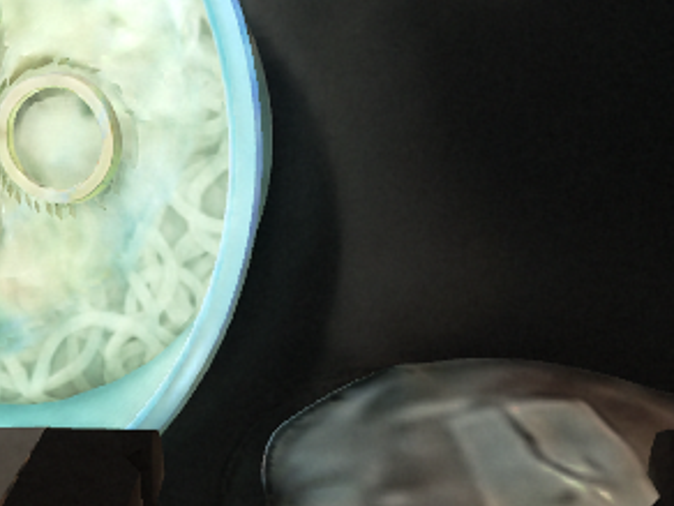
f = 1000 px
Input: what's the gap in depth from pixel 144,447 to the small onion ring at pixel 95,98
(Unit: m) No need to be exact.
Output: 0.17
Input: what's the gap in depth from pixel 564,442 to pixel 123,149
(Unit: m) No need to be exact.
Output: 0.03
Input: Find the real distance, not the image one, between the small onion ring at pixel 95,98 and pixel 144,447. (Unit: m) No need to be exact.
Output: 0.18
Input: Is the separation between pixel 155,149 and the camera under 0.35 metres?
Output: yes
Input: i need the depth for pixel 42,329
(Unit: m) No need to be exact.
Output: 0.27
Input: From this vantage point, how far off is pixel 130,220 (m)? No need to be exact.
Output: 0.26
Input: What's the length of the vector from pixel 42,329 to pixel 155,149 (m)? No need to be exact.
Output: 0.06
